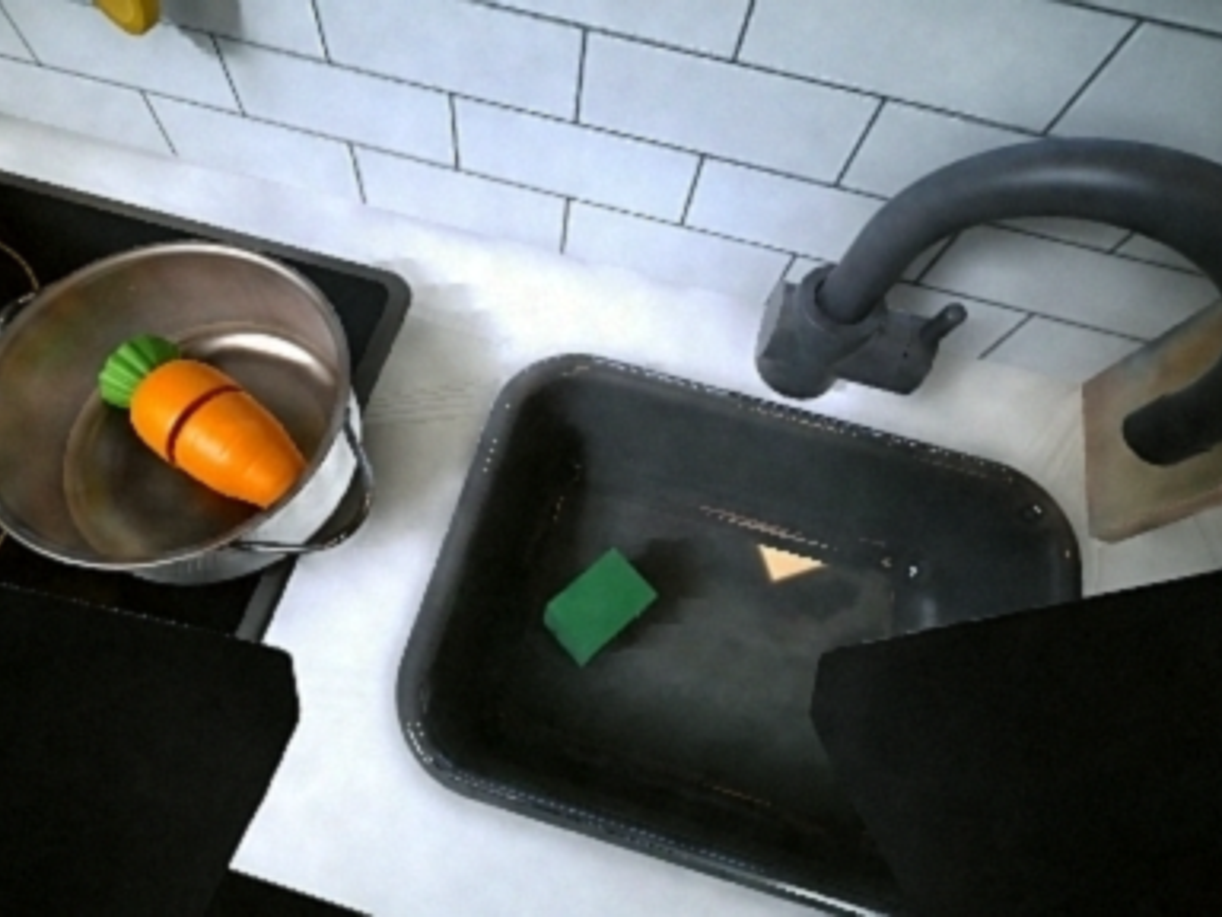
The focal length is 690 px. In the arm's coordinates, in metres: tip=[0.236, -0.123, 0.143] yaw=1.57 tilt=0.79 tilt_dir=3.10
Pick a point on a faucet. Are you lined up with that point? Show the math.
Faucet: at (806, 335)
Where the gripper would land if lowered vertically: (526, 732)
Offset right in the picture ≈ 0.105 m
Offset up in the picture ≈ 0.139 m
Picture right, in the arm's axes = (cos(yaw), sin(yaw)) = (cos(1.57), sin(1.57)) = (0.001, 1.000)
Picture up, in the arm's axes = (-sin(yaw), cos(yaw)) = (-1.000, 0.001)
Move = offset right * picture right + offset up * picture up = 0.105 * (0.001, 1.000) + 0.139 * (-1.000, 0.001) = (-0.139, 0.105) m
Goal = tip + move = (0.236, -0.123) + (-0.139, 0.105) = (0.097, -0.018) m
Length of the move = sqrt((-0.139)^2 + 0.105^2) = 0.174 m
Lined up (within 0.02 m)? 0.174 >= 0.02, so no
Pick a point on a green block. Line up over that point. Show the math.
Green block: at (593, 612)
Where the gripper would land if lowered vertically: (526, 732)
Offset right in the picture ≈ 0.026 m
Offset up in the picture ≈ 0.045 m
Picture right, in the arm's axes = (cos(yaw), sin(yaw)) = (cos(1.57), sin(1.57)) = (0.001, 1.000)
Picture up, in the arm's axes = (-sin(yaw), cos(yaw)) = (-1.000, 0.001)
Move = offset right * picture right + offset up * picture up = 0.026 * (0.001, 1.000) + 0.045 * (-1.000, 0.001) = (-0.045, 0.026) m
Goal = tip + move = (0.236, -0.123) + (-0.045, 0.026) = (0.191, -0.097) m
Length of the move = sqrt((-0.045)^2 + 0.026^2) = 0.052 m
Lined up to begin with (within 0.02 m)? 0.052 >= 0.02, so no
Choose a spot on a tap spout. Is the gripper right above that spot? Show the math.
Tap spout: at (1175, 199)
Where the gripper would land if lowered vertically: (526, 732)
Offset right in the picture ≈ 0.153 m
Offset up in the picture ≈ 0.114 m
Picture right, in the arm's axes = (cos(yaw), sin(yaw)) = (cos(1.57), sin(1.57)) = (0.001, 1.000)
Picture up, in the arm's axes = (-sin(yaw), cos(yaw)) = (-1.000, 0.001)
Move = offset right * picture right + offset up * picture up = 0.153 * (0.001, 1.000) + 0.114 * (-1.000, 0.001) = (-0.114, 0.153) m
Goal = tip + move = (0.236, -0.123) + (-0.114, 0.153) = (0.122, 0.030) m
Length of the move = sqrt((-0.114)^2 + 0.153^2) = 0.191 m
Lined up (within 0.02 m)? 0.191 >= 0.02, so no
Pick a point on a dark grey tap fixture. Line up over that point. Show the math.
Dark grey tap fixture: at (914, 367)
Where the gripper would land if lowered vertically: (526, 732)
Offset right in the picture ≈ 0.147 m
Offset up in the picture ≈ 0.128 m
Picture right, in the arm's axes = (cos(yaw), sin(yaw)) = (cos(1.57), sin(1.57)) = (0.001, 1.000)
Picture up, in the arm's axes = (-sin(yaw), cos(yaw)) = (-1.000, 0.001)
Move = offset right * picture right + offset up * picture up = 0.147 * (0.001, 1.000) + 0.128 * (-1.000, 0.001) = (-0.128, 0.147) m
Goal = tip + move = (0.236, -0.123) + (-0.128, 0.147) = (0.108, 0.024) m
Length of the move = sqrt((-0.128)^2 + 0.147^2) = 0.195 m
Lined up to begin with (within 0.02 m)? 0.195 >= 0.02, so no
